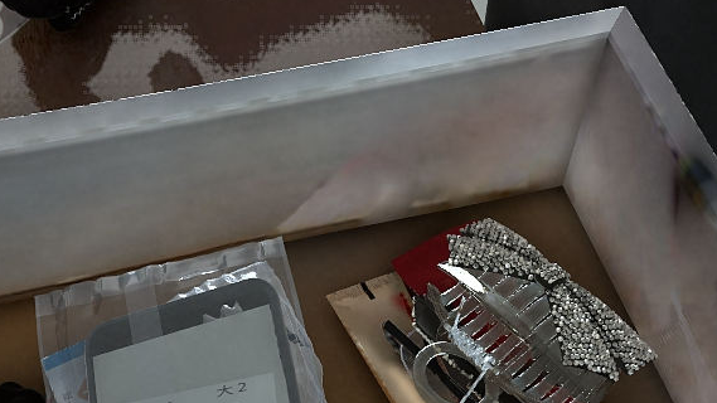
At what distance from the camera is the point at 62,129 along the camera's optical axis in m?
0.355

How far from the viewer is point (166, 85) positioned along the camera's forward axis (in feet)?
1.665

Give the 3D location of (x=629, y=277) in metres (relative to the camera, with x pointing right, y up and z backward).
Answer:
(0.116, -0.033, -0.416)

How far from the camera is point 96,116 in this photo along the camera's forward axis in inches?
14.12

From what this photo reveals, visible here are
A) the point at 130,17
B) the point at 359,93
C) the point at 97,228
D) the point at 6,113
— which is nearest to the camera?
the point at 359,93

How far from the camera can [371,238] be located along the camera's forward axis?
1.472ft

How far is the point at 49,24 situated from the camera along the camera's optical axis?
532 mm

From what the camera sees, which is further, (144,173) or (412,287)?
(412,287)

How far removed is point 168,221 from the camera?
412mm

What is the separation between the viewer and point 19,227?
389mm

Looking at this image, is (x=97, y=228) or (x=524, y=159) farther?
(x=524, y=159)

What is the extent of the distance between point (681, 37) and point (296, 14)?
20.5 centimetres

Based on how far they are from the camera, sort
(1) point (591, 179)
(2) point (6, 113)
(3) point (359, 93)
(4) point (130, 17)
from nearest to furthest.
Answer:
(3) point (359, 93) < (1) point (591, 179) < (2) point (6, 113) < (4) point (130, 17)

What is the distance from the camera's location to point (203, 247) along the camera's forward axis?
435 millimetres

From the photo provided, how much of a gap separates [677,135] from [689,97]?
159mm

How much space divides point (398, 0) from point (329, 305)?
0.198m

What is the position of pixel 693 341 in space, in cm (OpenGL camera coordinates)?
(12.9, -5.4, -37.2)

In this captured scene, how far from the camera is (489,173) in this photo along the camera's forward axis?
441mm

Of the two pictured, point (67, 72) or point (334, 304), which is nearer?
point (334, 304)

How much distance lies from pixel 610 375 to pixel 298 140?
0.490 feet

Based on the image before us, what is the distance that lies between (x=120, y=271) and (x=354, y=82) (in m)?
0.143

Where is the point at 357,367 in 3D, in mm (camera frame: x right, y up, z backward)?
(0, -70, -412)

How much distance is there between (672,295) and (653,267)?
1.5cm
